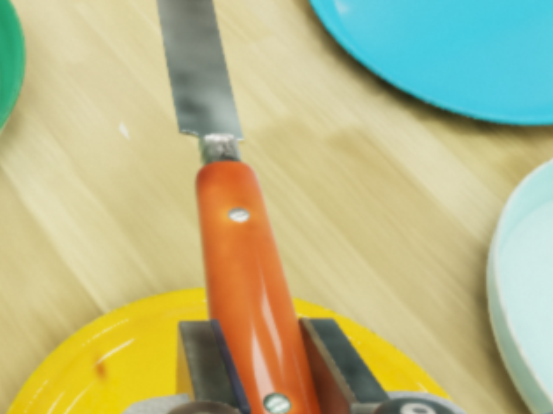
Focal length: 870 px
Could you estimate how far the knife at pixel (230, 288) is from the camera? approximately 164 millimeters
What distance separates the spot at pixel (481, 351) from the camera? approximately 354 millimeters
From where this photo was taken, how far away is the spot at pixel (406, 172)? approximately 406 millimeters
